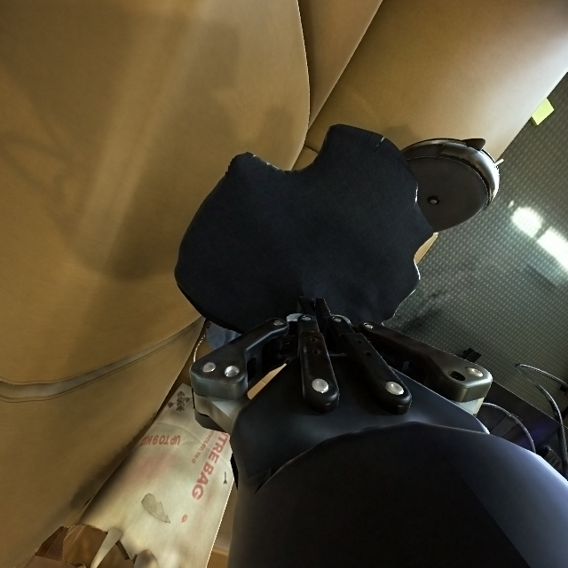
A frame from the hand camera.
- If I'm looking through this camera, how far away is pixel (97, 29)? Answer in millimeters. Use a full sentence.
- Along the camera's viewing axis, pixel (97, 29) is 160 millimeters out.
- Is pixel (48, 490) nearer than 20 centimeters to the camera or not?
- no
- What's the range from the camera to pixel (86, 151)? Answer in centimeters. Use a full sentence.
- Pixel (86, 151) lies at roughly 18.2 centimeters from the camera.
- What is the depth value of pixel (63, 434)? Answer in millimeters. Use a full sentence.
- Seen from the camera, pixel (63, 434) lies at a depth of 320 millimeters.
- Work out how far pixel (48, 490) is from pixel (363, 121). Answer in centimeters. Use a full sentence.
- The direct distance between pixel (48, 490) and pixel (363, 121) works out to 104.3 centimeters.
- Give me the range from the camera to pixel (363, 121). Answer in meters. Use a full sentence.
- From the viewpoint of this photo, pixel (363, 121) is 0.527 meters away.
